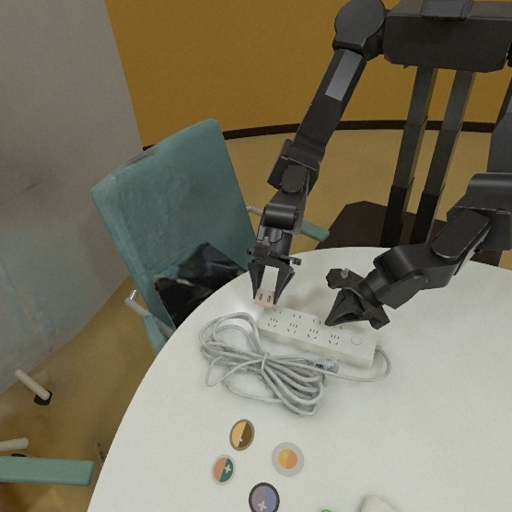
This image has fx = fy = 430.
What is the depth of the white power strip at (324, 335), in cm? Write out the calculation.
True span ≈ 23.4 cm
Opposite edges: (260, 316), (378, 351)
Span in the image = sqrt((378 - 260)^2 + (351 - 316)^2) = 123 px
Depth = focal length * true span / span in the image = 430 * 23.4 / 123 = 81.8 cm
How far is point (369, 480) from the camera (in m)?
0.685
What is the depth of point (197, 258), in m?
1.262
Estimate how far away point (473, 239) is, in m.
0.746
